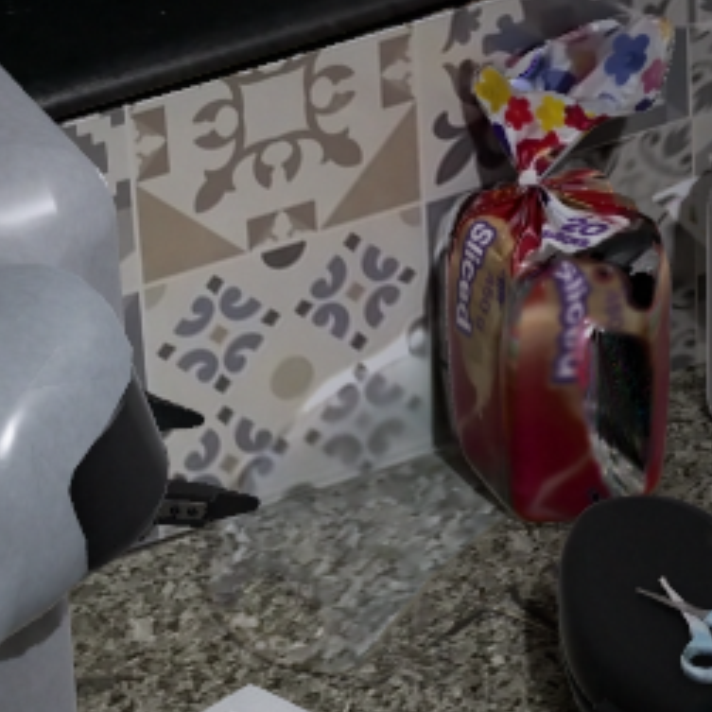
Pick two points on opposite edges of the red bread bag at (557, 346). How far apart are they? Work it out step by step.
Actual size ≈ 28.2 cm
Endpoints: (556, 521), (561, 34)
Apparent size = √((561 - 556)² + (521 - 34)²) = 487 px
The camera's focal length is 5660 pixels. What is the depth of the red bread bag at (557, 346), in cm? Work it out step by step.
Distance = focal length × actual size / apparent size = 5660 × 28.2 / 487 = 327.7 cm
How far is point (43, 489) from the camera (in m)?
2.321
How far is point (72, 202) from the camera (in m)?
2.439
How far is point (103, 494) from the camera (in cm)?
236.6
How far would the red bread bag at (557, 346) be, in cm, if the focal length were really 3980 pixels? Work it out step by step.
Distance = focal length × actual size / apparent size = 3980 × 28.2 / 487 = 230.5 cm
